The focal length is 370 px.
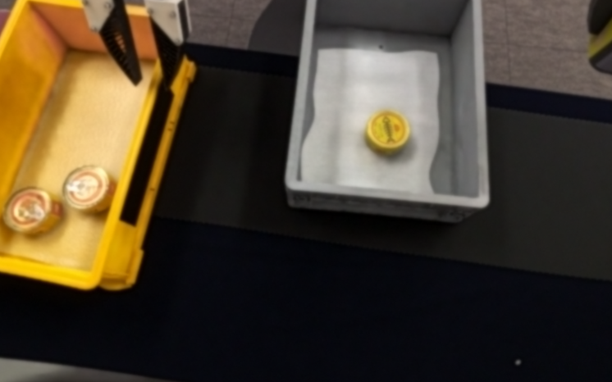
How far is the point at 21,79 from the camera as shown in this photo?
0.627 m

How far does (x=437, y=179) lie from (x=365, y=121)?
166mm

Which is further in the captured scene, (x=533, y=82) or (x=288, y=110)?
(x=533, y=82)

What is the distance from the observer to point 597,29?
388mm

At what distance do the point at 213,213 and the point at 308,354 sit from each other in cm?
27.5

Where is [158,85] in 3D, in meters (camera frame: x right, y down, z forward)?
(-0.225, -0.161, 0.571)

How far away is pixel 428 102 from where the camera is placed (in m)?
0.698

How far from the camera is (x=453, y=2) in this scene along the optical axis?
0.664 m

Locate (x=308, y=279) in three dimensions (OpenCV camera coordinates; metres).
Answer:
(0.003, 0.146, 0.612)

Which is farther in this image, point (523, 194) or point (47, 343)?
point (523, 194)

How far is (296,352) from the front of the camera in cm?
58.1

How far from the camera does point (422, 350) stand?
1.916ft

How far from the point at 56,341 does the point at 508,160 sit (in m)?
0.811

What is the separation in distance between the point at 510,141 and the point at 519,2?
136.4cm

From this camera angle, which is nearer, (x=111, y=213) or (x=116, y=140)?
(x=111, y=213)

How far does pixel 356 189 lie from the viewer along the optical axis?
0.536 meters

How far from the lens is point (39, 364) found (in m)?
0.906
